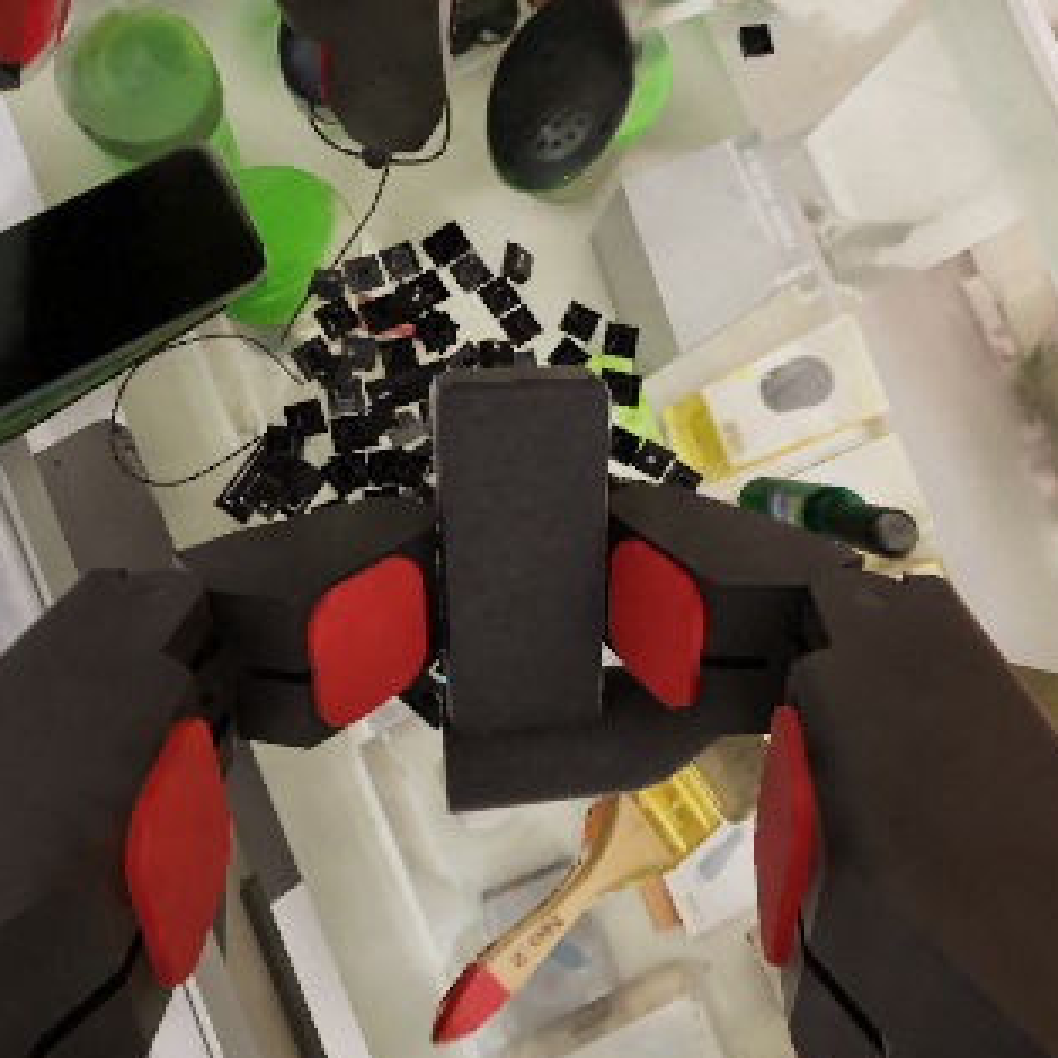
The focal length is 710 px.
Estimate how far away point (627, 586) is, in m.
0.17
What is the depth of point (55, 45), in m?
0.36
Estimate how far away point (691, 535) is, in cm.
15.9
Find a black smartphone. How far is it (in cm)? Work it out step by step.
Location: (42, 299)
Opposite edges: (34, 216), (110, 374)
Size in pixels = √((110 - 34)² + (374 - 216)²) = 175 px
Actual size ≈ 8.3 cm
Distance = focal length · actual size / size in pixels = 710 · 8.3 / 175 = 33.7 cm
